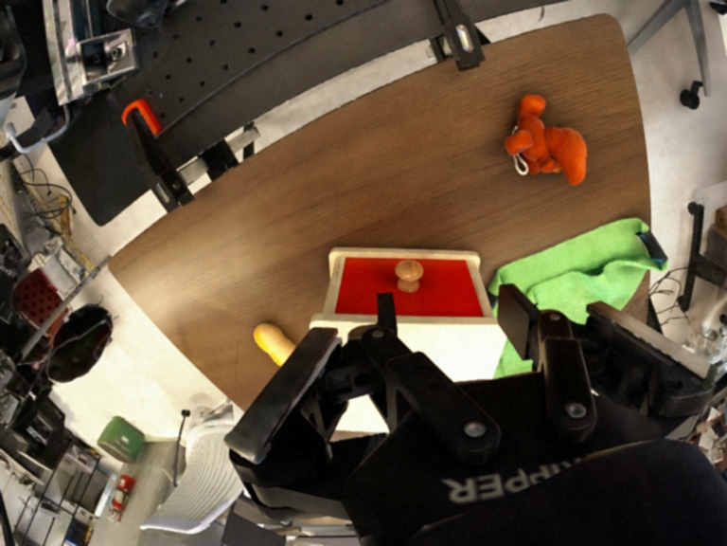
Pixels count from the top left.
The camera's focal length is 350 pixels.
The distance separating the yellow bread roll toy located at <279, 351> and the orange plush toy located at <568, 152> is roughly 36 cm.
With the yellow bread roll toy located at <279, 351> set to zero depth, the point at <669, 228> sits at 59 cm.
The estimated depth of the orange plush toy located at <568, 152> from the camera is 23 cm.
